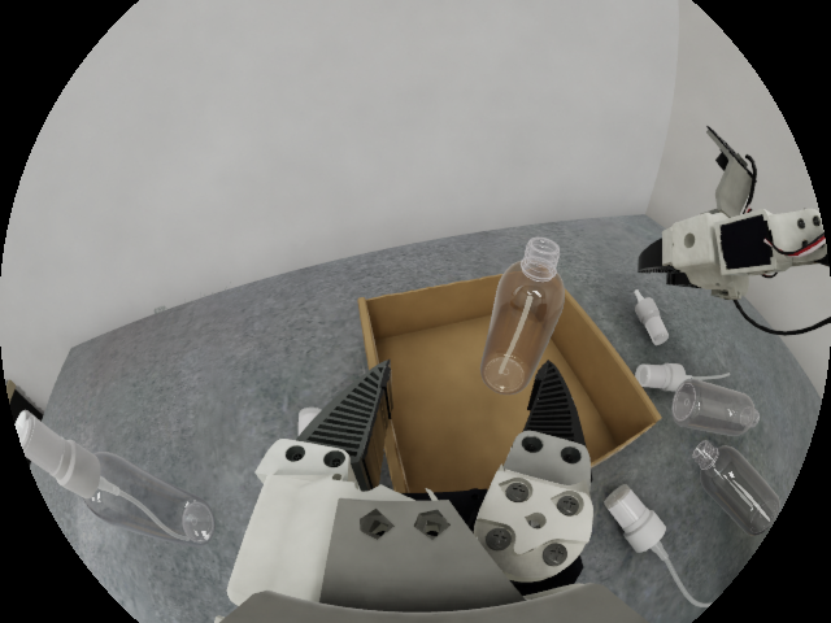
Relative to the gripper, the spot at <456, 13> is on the right.
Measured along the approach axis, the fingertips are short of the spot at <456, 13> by 0.18 meters.
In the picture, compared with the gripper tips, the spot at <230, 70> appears higher.
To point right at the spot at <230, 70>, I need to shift 0.17 meters to the left and 0.19 meters up.
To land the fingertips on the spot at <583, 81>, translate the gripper 0.21 meters to the right, 0.23 meters up and 0.24 meters forward.
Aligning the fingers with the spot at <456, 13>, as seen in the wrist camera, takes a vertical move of 0.25 meters up.
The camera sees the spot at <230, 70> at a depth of 0.15 meters.
